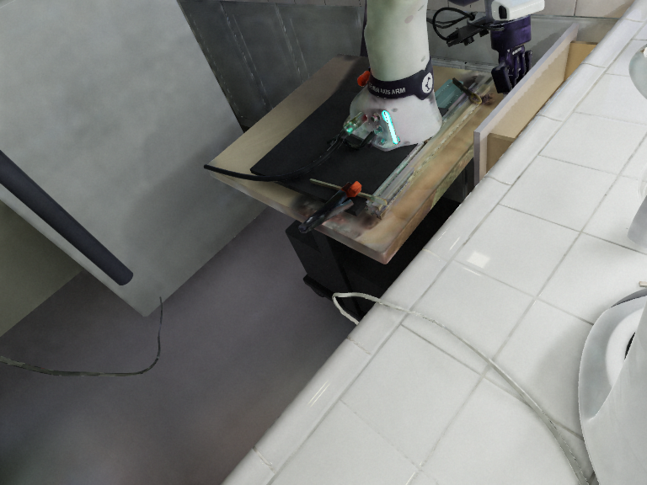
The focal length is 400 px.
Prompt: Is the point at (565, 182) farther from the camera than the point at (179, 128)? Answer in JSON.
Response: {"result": false}

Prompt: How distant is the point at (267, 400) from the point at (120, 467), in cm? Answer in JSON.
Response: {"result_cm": 58.5}

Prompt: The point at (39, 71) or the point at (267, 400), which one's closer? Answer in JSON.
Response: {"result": "point at (39, 71)"}

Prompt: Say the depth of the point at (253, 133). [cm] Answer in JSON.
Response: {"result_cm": 111.2}

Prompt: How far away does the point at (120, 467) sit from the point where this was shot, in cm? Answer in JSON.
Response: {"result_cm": 144.1}

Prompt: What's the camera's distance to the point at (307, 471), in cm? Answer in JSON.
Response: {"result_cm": 39.6}

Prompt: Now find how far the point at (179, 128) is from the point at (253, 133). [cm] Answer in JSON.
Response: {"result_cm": 58.5}

